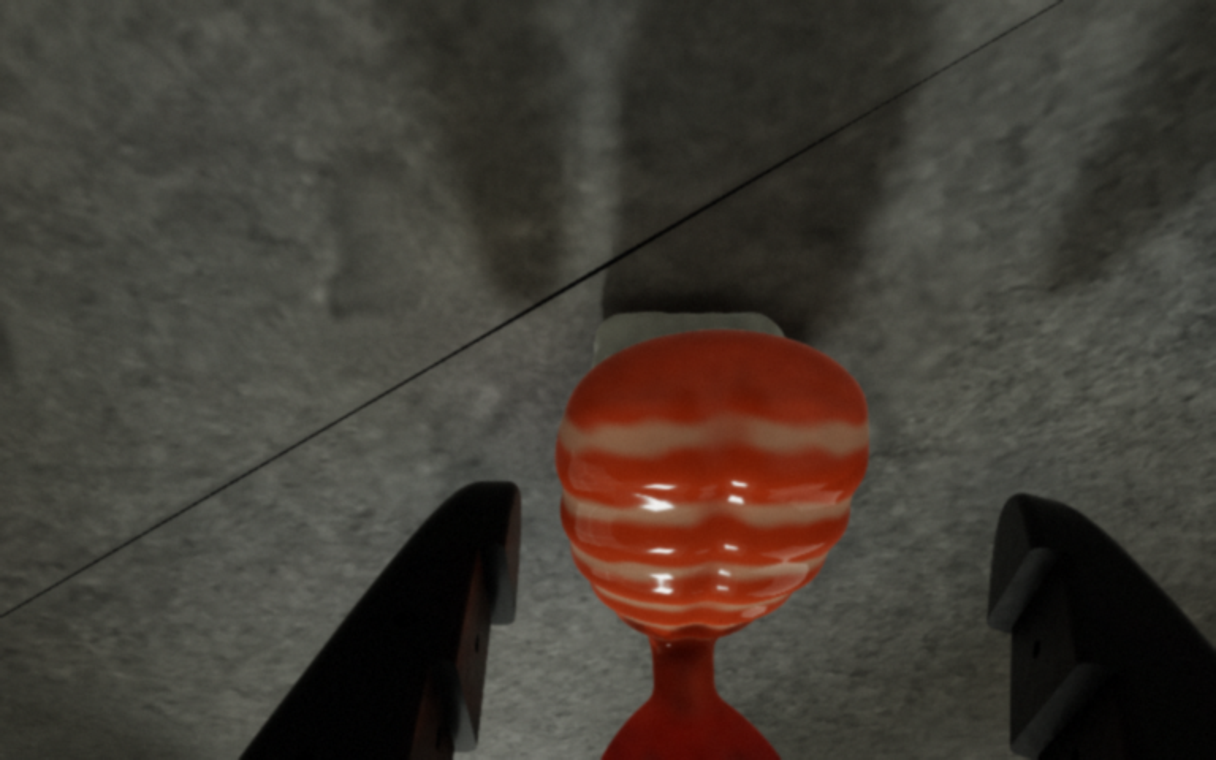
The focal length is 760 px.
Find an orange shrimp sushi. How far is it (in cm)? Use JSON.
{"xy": [735, 502], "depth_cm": 5.2}
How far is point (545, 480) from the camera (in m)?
0.087
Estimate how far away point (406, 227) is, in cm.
6.4
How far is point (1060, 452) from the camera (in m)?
0.085
